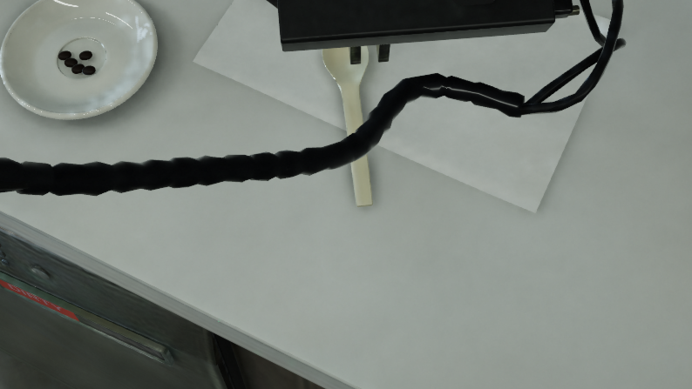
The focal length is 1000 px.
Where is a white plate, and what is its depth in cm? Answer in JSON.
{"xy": [55, 30], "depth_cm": 78.8}
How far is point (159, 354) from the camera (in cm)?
82.3
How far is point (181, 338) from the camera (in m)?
0.772
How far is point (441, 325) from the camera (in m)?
0.660
